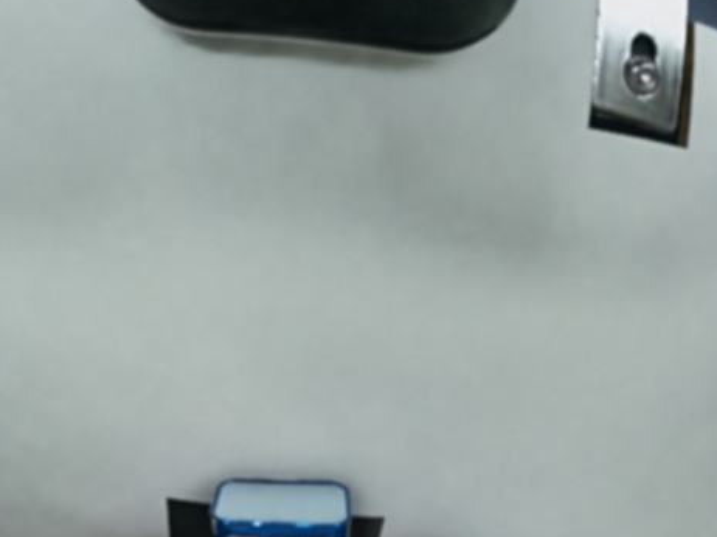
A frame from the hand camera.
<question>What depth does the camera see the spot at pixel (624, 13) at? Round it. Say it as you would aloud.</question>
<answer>Twelve centimetres</answer>
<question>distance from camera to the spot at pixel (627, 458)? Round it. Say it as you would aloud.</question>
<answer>Fifteen centimetres</answer>
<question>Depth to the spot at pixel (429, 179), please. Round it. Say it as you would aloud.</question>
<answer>Twelve centimetres</answer>
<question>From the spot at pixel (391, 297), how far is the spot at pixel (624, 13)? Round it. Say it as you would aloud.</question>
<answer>Ten centimetres</answer>
